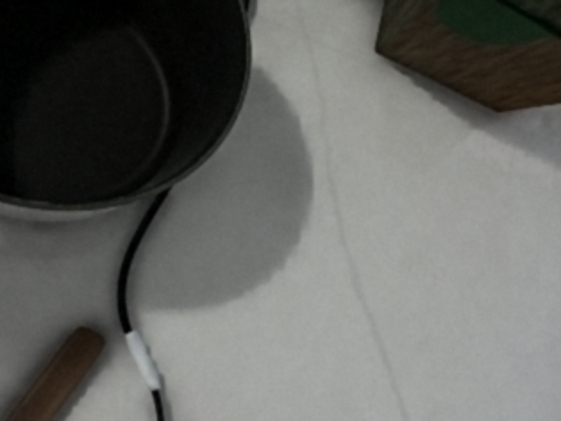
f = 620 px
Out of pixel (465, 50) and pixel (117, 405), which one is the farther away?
pixel (465, 50)
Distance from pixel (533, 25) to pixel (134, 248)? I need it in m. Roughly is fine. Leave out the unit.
0.28
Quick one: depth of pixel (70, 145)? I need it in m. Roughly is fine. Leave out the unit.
0.38
